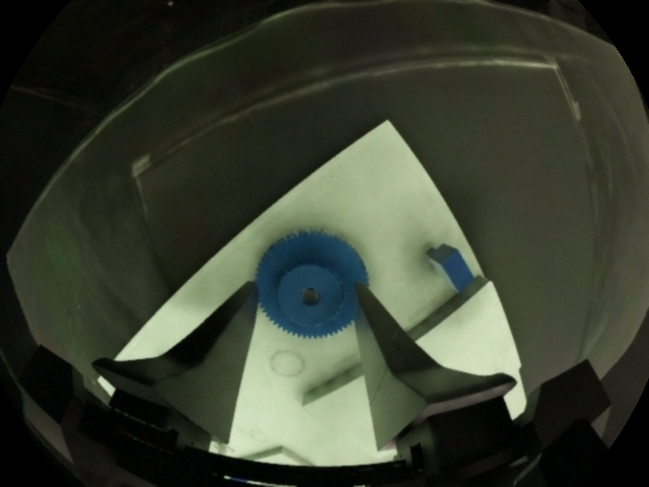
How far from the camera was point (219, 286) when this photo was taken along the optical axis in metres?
0.137

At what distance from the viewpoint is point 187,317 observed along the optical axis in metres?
0.142

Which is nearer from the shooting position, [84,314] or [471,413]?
[471,413]

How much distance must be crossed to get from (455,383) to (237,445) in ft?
0.776

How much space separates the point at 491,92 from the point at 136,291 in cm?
30.4

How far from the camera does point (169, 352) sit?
0.205 ft

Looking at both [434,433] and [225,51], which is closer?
[434,433]

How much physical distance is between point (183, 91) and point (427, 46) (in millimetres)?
167

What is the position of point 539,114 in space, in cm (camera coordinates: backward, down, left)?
(-12.1, -10.5, -17.5)

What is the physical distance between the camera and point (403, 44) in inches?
4.54

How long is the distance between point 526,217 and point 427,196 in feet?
0.306

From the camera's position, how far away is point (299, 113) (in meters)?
0.126

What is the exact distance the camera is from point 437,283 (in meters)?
0.137

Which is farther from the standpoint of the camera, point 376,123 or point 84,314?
point 84,314

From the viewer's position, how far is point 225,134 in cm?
12.8

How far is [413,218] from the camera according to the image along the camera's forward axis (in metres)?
0.130

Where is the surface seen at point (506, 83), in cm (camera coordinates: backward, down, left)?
(-11.8, -12.1, -13.8)
